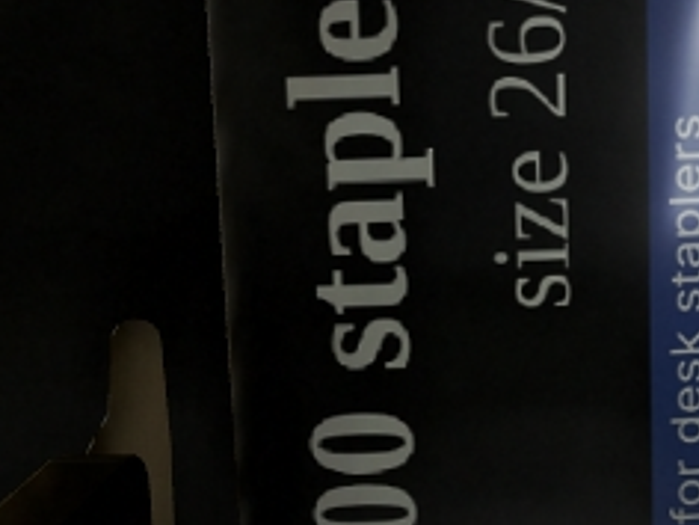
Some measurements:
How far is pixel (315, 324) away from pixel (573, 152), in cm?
about 2.2 centimeters
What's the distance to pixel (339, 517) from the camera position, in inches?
about 3.3 inches
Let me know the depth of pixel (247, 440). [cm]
about 8.5 centimeters
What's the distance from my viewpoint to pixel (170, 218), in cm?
about 11.2 centimeters
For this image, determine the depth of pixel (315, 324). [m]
about 0.082 meters
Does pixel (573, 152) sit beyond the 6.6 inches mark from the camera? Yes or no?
no
